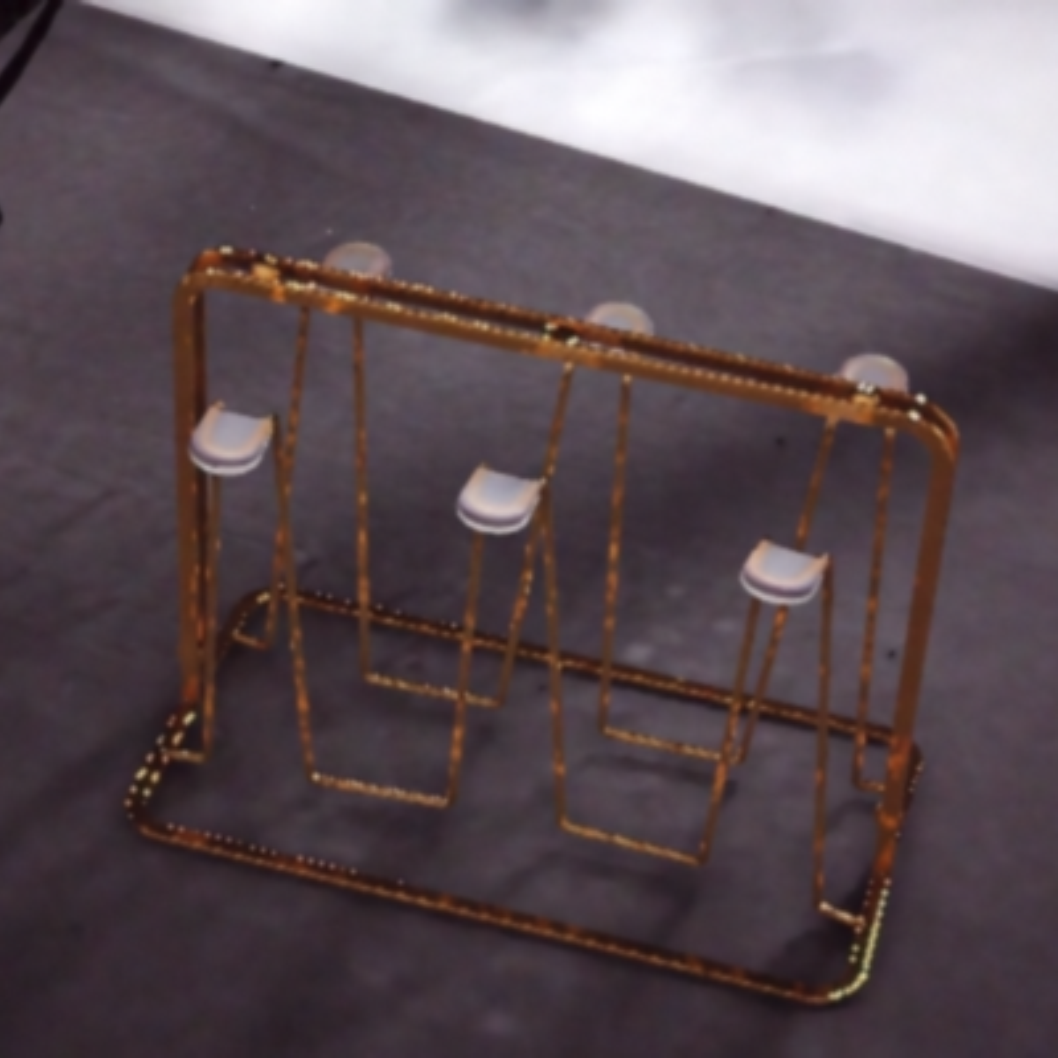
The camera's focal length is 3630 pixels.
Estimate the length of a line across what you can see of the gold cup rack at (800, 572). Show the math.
True span ≈ 19.4 cm
Edge pixels: (463, 917), (596, 307)
Span in the image = √((596 − 463)² + (917 − 307)²) = 624 px
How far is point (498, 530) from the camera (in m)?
1.01
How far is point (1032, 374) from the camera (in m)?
1.35
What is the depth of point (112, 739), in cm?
115.2
